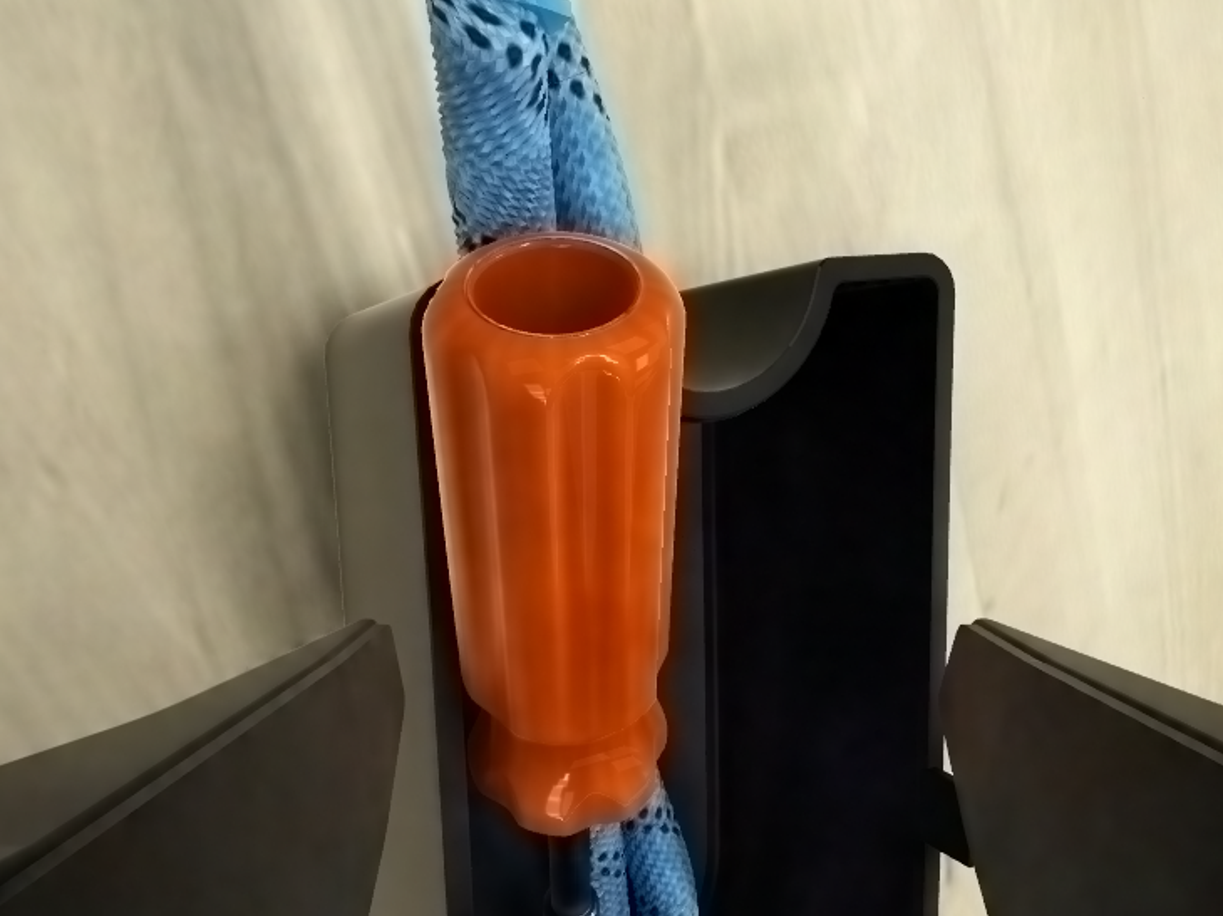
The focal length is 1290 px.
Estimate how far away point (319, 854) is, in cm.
8.8
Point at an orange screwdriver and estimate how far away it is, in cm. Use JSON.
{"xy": [570, 315], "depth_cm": 15.2}
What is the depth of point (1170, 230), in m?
0.33
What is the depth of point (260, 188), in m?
0.21
